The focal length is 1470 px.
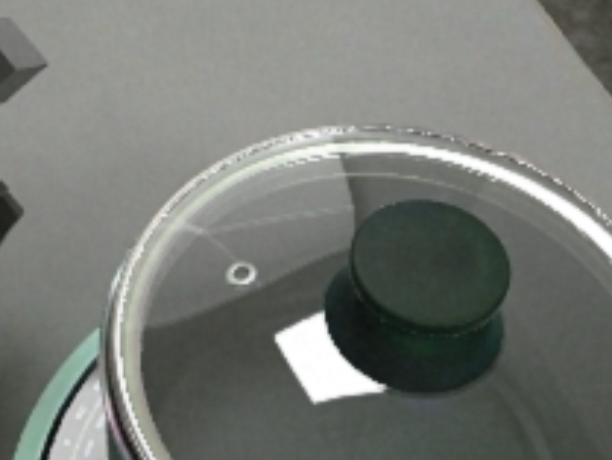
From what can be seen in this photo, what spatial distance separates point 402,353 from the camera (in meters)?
0.467

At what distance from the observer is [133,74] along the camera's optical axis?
786 mm

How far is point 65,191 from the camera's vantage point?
0.731 metres

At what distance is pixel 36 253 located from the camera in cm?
70.5

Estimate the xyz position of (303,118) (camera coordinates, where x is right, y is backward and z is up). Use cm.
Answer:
(-0.2, -78.1, 5.9)

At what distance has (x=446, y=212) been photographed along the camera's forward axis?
0.473m

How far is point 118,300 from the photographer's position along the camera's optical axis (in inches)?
19.40

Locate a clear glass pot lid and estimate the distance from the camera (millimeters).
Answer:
(437,323), 447 millimeters

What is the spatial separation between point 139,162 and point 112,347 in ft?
0.912

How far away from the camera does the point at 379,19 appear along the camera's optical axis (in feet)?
2.738

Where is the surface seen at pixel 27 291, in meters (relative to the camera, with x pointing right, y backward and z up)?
(-0.132, -0.690, -0.029)

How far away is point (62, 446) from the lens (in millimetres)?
561
